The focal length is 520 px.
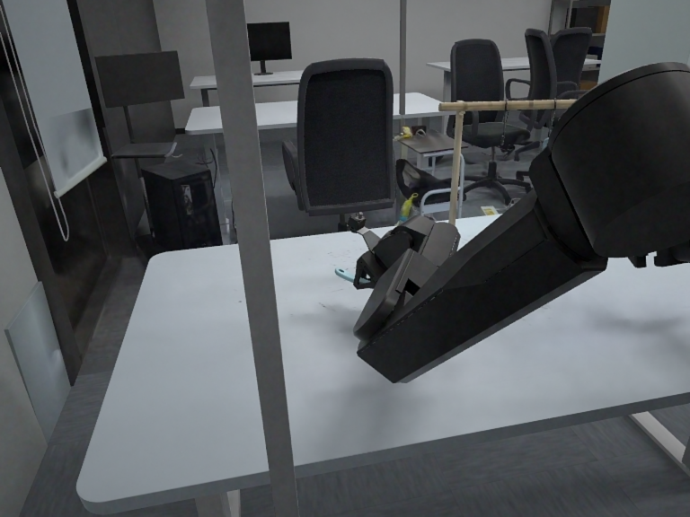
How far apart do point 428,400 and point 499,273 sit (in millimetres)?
396

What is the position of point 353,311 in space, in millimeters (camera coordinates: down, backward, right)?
(110, -1072, 18)

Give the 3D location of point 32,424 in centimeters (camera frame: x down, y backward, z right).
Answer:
(55.0, -173.5, -103.6)

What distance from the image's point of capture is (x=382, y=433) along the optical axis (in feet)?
2.496

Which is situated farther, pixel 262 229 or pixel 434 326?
pixel 434 326

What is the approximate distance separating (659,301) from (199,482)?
3.071 ft

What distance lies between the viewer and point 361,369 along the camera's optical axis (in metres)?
0.899

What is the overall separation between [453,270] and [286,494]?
1.142ft

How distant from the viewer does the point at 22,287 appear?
1.784 m

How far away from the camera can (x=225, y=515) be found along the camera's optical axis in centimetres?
121.9

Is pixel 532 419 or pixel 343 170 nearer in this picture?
pixel 532 419

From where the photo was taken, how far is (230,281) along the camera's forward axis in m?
1.215

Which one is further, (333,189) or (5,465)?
(333,189)

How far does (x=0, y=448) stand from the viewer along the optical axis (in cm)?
151.5

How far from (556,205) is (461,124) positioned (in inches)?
27.12

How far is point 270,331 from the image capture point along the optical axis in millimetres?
542

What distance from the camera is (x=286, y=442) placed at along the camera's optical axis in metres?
0.609

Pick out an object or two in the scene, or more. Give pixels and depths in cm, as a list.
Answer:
- wooden hanging rack (458, 108): 104.9 cm
